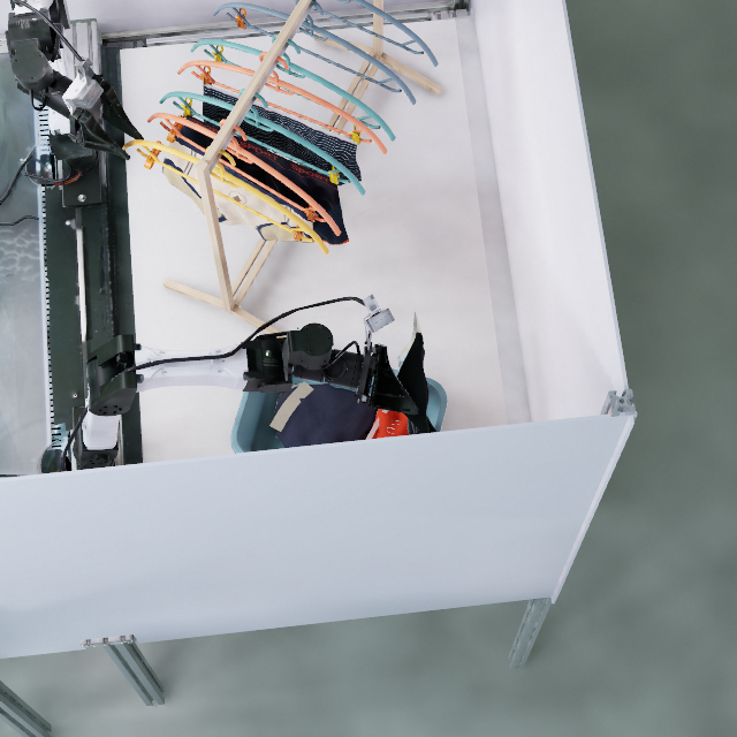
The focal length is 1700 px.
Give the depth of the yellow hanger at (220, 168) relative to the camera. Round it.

2.7 meters

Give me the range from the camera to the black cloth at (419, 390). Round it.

2.7 meters

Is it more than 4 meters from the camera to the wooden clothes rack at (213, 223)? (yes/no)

no

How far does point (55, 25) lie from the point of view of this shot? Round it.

2.7 meters

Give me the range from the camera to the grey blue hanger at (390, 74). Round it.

2.8 meters

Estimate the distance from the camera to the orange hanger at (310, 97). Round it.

2.8 meters

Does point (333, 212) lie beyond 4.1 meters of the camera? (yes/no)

no

